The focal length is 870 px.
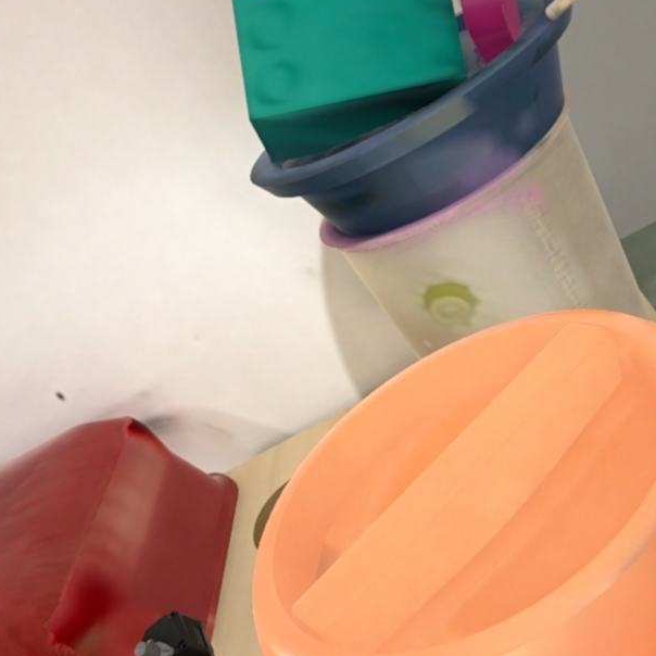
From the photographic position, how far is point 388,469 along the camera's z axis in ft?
0.984

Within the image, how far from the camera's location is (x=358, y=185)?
1.739 feet

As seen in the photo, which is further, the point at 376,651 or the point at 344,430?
the point at 344,430

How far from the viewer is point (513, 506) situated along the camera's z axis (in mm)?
250

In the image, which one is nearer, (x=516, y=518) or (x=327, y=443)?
(x=516, y=518)

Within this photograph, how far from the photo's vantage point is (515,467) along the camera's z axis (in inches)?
9.79

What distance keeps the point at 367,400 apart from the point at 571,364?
0.271 feet

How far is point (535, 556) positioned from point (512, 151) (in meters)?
0.344

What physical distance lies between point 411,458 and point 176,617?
0.211m

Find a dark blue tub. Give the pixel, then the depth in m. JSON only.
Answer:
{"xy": [413, 181], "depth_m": 0.521}

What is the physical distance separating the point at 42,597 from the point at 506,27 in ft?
1.591

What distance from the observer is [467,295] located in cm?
56.3

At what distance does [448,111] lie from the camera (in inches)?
18.87

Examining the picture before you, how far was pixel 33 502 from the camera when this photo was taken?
0.733 meters

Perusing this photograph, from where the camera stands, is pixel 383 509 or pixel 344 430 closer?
pixel 383 509

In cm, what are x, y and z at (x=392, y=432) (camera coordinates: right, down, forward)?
(2.3, 3.7, 31.0)

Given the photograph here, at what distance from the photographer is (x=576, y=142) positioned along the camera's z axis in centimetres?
57.6

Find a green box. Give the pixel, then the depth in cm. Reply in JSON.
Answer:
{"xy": [355, 49], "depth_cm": 52.6}

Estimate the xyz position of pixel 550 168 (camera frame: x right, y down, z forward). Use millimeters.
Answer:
(139, -100, 544)
